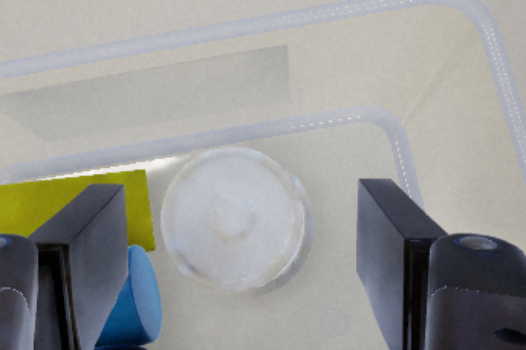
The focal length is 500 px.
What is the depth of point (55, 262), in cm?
7.4
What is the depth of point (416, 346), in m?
0.08
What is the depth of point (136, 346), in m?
0.15
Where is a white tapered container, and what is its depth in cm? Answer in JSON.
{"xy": [254, 242], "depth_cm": 12.9}
